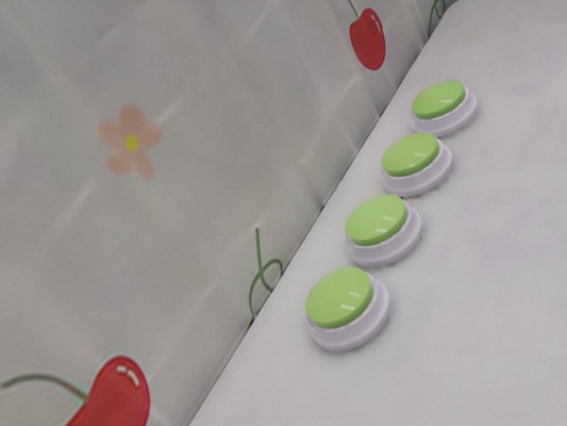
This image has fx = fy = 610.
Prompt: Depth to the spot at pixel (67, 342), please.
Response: About 0.519 metres.

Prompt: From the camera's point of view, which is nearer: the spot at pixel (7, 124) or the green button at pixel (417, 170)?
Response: Should be the spot at pixel (7, 124).

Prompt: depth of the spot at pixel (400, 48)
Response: Looks like 0.945 metres.

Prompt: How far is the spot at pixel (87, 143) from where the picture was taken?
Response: Around 0.543 metres.

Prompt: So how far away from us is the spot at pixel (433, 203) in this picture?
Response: 0.672 metres from the camera.

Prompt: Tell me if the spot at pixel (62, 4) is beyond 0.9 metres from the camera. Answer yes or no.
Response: no

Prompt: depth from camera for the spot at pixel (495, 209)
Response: Estimated at 0.614 metres.

